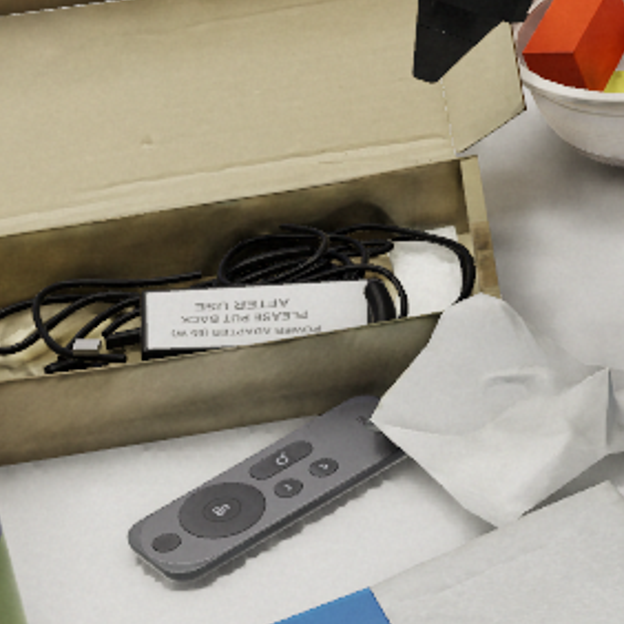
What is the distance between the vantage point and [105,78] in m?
1.844

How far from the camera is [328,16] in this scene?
6.059ft

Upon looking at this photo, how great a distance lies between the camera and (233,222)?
181.6 cm

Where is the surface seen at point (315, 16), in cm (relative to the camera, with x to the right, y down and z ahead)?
(0.2, -14.4, 184.8)

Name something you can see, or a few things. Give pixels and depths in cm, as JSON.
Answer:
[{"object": "grey remote", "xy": [268, 501], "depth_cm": 167.1}, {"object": "white crumpled tissue", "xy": [468, 392], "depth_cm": 169.0}, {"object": "white slab", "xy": [483, 609], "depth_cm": 157.9}]

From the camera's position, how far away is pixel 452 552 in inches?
63.49

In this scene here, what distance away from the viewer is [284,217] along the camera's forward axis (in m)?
1.816

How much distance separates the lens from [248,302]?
1.747 meters

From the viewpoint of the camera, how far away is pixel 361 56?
183.5cm

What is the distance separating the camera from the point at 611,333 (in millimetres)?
1747

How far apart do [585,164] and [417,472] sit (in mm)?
246

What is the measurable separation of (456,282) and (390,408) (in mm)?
109

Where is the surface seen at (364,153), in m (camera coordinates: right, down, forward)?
(0.025, -0.076, 1.812)
